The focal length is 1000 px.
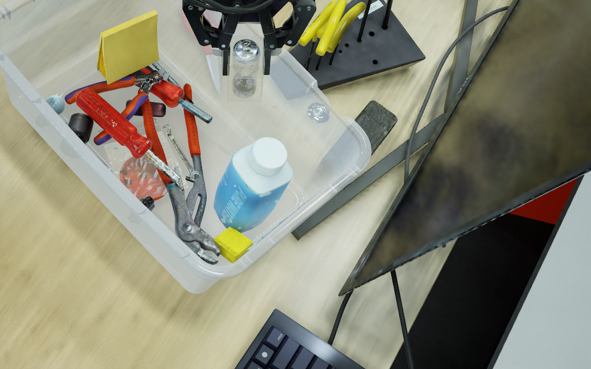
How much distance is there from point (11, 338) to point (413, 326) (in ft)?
3.750

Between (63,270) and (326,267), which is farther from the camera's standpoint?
(326,267)

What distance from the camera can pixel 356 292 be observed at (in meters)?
1.207

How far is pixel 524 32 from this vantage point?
1.236m

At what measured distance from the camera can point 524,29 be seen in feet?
4.096

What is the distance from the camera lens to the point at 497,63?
1.242 m

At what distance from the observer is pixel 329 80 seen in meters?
1.316

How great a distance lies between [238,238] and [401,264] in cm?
24.0

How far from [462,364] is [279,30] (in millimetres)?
1182

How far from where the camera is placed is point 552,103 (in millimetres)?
963

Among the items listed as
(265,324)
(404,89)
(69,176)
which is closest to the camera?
(265,324)

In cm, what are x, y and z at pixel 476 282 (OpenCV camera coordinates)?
(39.1, 21.3, 215.3)

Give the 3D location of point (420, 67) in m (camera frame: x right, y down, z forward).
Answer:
(0.175, -0.165, 1.399)

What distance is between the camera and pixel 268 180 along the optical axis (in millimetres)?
1093

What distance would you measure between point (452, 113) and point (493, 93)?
10.0 cm

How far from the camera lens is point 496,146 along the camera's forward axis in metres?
1.016

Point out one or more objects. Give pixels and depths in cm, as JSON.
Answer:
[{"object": "red screwdriver", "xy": [123, 130], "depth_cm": 117.0}, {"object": "blue bottle", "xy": [251, 205], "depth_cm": 111.8}, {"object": "large pliers", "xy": [201, 239], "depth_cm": 115.9}, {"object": "clear container", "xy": [244, 91], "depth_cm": 110.9}]

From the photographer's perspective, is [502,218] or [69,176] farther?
[502,218]
